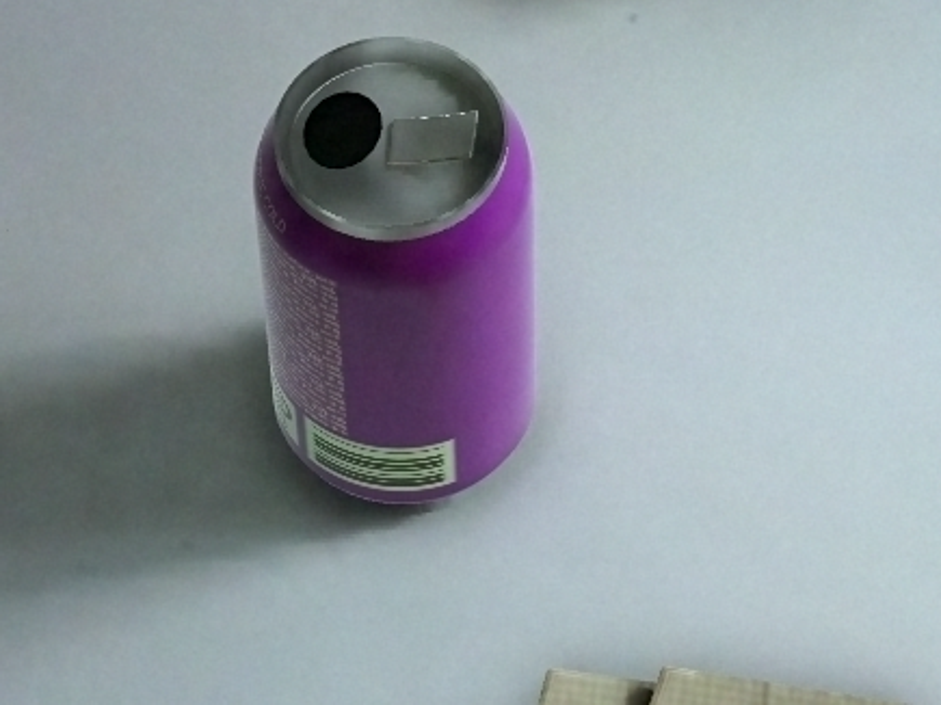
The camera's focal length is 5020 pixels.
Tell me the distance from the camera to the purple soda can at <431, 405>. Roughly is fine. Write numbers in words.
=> One hundred twenty-one centimetres.
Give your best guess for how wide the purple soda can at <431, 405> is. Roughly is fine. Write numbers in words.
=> Six centimetres.
